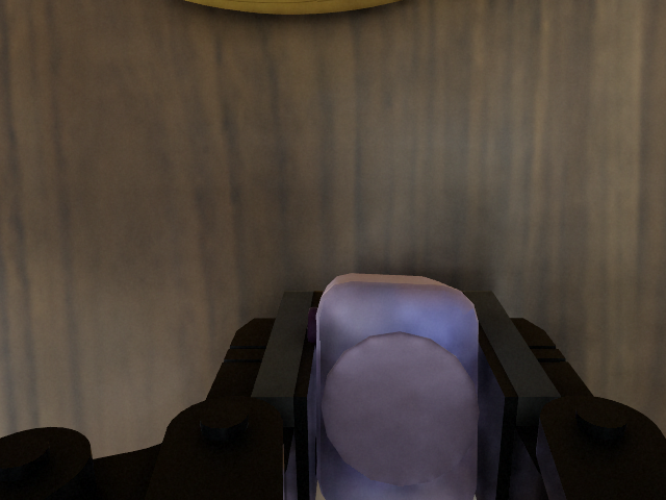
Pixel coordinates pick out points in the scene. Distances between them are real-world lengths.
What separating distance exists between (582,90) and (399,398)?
0.243 feet

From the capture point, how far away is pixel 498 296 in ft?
0.381

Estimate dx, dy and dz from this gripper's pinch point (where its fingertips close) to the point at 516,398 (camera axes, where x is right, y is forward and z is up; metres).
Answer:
(0.012, -0.032, 0.001)

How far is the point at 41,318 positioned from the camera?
0.119 metres

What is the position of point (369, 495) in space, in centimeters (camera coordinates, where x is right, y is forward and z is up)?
(0.5, 7.8, -3.3)

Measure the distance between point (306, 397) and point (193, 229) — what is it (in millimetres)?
58

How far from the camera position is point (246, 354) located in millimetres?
87

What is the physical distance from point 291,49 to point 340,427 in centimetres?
7.3

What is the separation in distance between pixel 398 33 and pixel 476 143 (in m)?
0.026

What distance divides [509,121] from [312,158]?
1.54 inches

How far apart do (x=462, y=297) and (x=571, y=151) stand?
5.2cm

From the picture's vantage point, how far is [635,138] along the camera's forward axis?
11.3 cm

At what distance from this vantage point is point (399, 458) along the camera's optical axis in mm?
77

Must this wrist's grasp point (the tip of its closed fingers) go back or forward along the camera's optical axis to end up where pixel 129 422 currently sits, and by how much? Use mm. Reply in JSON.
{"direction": "forward", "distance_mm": 20}

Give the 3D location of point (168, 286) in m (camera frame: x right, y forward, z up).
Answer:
(-0.033, 0.118, -0.007)

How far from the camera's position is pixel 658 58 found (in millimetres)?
112

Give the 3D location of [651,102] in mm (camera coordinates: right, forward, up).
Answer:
(62, 113, 29)

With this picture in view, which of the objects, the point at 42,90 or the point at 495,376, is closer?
the point at 495,376

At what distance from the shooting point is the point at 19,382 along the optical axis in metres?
0.120

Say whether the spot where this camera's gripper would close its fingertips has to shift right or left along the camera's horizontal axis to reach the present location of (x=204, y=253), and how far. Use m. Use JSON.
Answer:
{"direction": "left", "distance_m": 0.035}

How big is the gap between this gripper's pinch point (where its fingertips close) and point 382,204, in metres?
0.031

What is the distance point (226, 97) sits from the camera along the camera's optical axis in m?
0.115

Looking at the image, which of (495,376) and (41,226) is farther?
(41,226)

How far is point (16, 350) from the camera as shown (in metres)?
0.120
